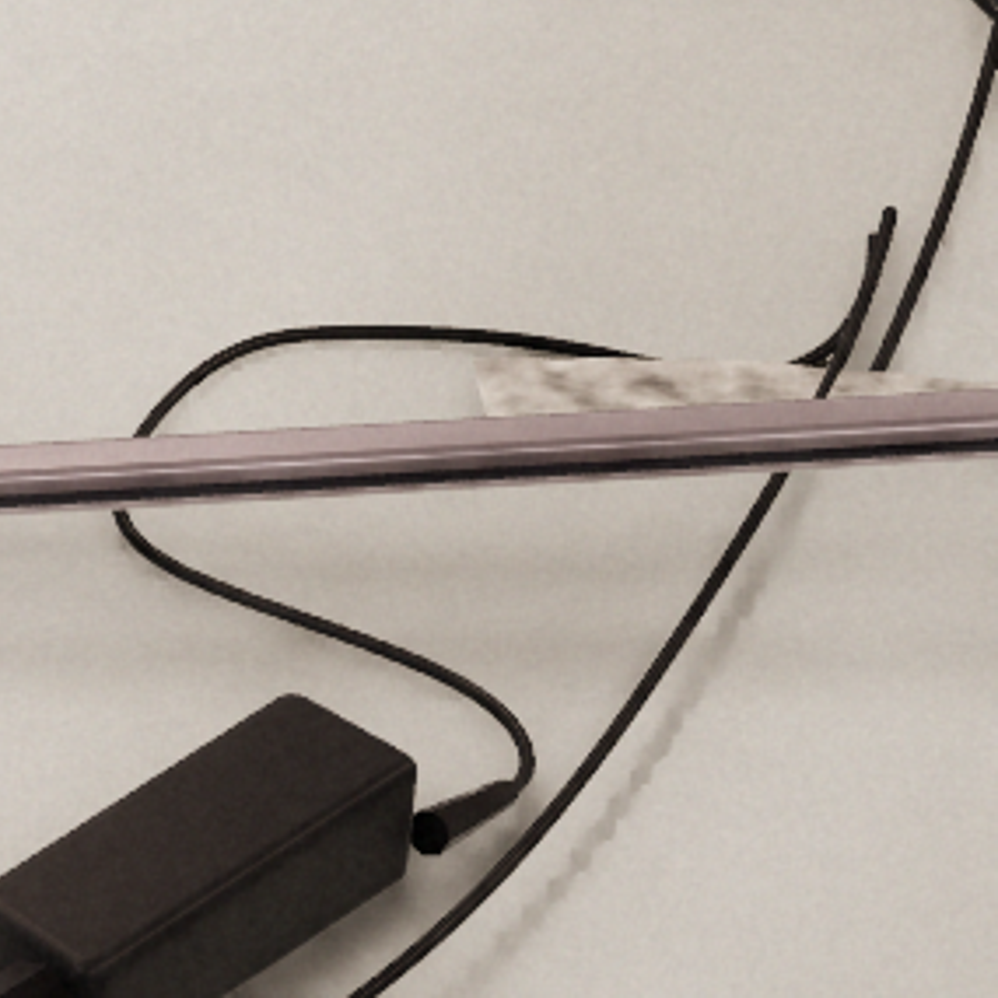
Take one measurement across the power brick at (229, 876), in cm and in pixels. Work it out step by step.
Physical span ≈ 4.4 cm
Edges: (161, 770), (282, 958)
Span in the image = sqrt((282 - 161)^2 + (958 - 770)^2) = 224 px
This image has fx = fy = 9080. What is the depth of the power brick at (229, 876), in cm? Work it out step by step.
Depth = focal length * physical span / span in the image = 9080 * 4.4 / 224 = 178.4 cm
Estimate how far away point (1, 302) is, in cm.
202.7
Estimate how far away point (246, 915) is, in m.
1.777
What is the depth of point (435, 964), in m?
1.800
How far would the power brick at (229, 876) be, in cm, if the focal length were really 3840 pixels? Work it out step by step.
Depth = focal length * physical span / span in the image = 3840 * 4.4 / 224 = 75.4 cm
